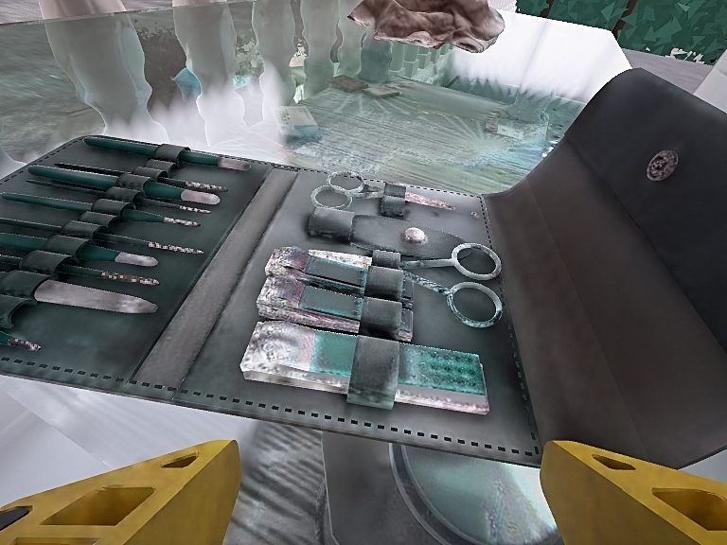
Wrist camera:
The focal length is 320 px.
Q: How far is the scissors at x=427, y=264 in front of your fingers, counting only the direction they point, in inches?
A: About 2.5 inches
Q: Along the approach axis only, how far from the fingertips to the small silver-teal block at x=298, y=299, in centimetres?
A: About 3.5 centimetres
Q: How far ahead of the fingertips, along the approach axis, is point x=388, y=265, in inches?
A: About 2.3 inches
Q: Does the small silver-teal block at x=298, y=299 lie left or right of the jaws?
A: Left
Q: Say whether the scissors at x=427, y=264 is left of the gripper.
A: No
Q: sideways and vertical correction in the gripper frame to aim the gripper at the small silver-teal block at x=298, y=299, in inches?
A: Left 1.1 inches, up 1.1 inches
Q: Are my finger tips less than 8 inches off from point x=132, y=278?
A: Yes
